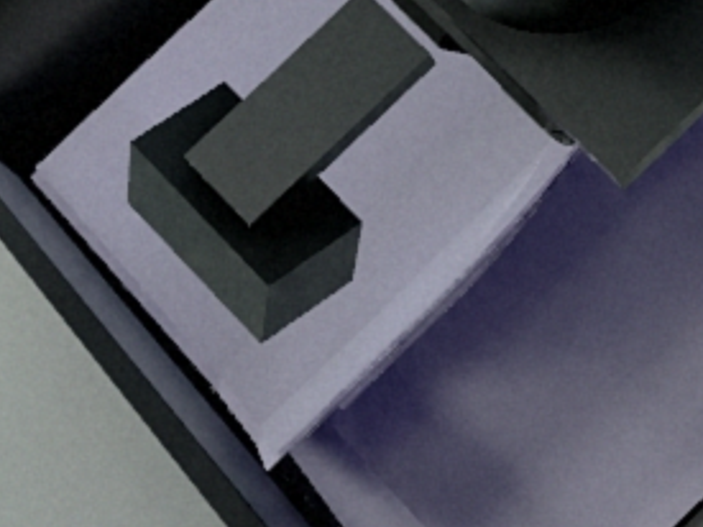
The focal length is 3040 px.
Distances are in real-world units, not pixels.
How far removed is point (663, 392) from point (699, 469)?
3.0cm

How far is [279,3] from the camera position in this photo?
0.938 metres

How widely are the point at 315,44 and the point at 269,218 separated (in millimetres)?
35

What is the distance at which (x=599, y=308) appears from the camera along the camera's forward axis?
775 mm

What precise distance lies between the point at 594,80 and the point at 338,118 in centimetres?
5.1

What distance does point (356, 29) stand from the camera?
0.590 m

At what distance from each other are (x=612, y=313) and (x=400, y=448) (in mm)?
66

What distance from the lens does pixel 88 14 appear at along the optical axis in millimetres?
964

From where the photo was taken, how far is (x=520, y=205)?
698 mm

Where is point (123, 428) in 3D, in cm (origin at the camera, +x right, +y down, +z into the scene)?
(-6.5, 4.7, 87.1)

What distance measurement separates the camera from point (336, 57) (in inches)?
23.19

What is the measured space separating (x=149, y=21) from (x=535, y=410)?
0.863ft

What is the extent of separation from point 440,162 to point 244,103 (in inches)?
9.56

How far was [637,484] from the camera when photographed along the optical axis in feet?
2.388

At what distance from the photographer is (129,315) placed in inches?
34.70

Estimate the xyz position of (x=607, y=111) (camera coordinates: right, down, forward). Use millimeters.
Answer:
(50, -30, 589)

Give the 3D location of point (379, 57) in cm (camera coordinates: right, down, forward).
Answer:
(0.5, -4.0, 58.7)

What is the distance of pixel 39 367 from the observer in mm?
913
